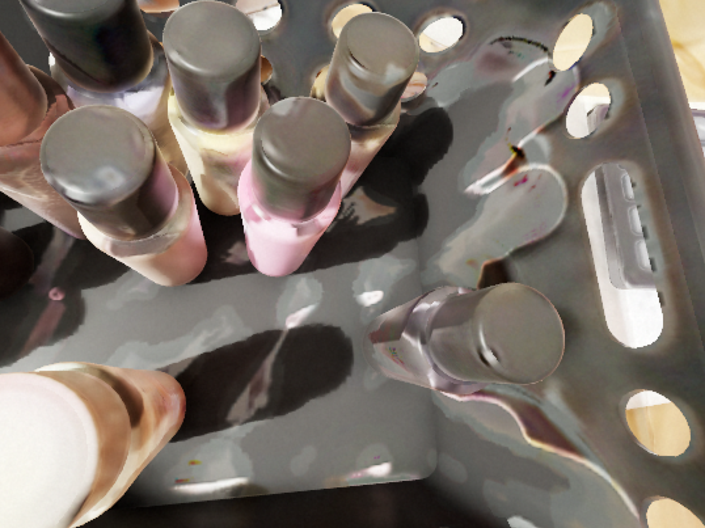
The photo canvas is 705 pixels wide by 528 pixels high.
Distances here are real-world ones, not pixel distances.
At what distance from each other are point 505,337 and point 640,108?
66mm

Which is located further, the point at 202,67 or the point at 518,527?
the point at 518,527

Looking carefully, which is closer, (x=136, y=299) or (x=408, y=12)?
(x=408, y=12)

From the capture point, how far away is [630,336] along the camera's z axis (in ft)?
0.662

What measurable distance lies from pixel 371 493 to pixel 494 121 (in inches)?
5.58

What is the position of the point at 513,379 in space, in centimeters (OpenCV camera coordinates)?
(3.4, 2.5, 9.1)

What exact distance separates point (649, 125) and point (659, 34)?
0.023 m

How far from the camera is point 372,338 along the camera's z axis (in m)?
0.152

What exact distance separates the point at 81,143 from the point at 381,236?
12.7cm

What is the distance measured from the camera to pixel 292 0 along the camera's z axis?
12.0cm

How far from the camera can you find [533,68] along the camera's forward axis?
13.2cm

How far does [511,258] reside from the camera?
13.8cm

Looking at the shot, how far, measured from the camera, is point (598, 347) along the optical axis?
0.111 meters

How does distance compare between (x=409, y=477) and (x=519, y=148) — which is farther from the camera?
(x=409, y=477)

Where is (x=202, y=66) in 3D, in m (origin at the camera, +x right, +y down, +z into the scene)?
(-0.033, -0.044, 0.087)

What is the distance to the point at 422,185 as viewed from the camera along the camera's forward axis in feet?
0.612

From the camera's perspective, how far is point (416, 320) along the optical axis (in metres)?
0.117
